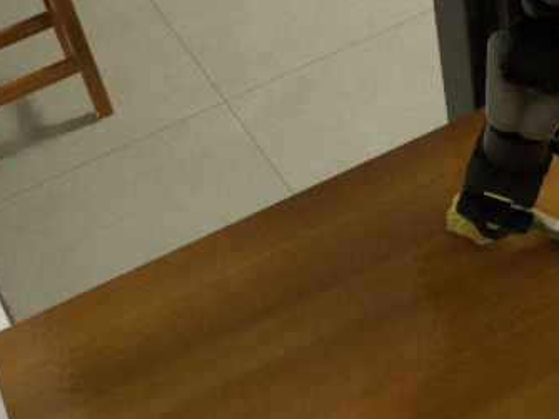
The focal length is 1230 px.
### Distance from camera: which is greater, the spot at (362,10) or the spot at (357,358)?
The spot at (362,10)

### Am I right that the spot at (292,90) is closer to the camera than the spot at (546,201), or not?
Nope

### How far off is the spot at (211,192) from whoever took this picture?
2.48 meters

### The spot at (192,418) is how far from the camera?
1.14 meters

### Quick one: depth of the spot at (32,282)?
2.40 meters

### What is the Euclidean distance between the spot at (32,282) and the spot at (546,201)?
1.38 meters

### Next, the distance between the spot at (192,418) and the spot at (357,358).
0.16 meters

